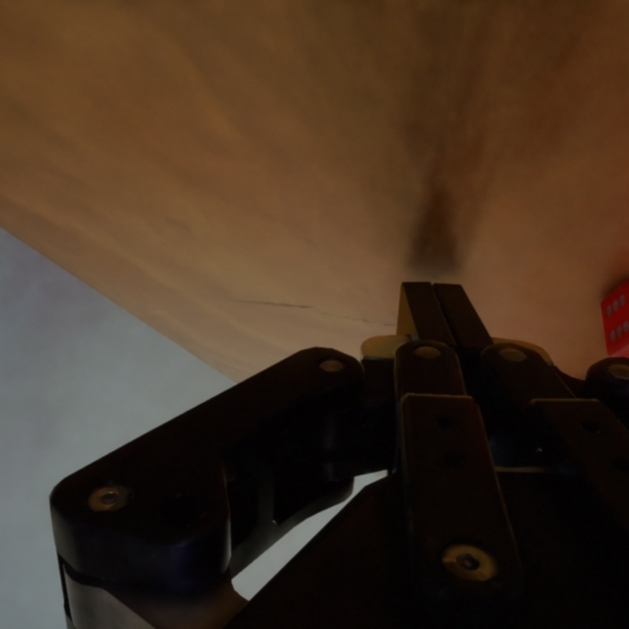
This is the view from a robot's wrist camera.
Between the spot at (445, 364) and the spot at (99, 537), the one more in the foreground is the spot at (99, 537).
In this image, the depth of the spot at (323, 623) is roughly 2.9 inches.
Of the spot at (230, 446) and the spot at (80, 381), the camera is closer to the spot at (230, 446).
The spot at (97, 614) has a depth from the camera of 3.4 inches.
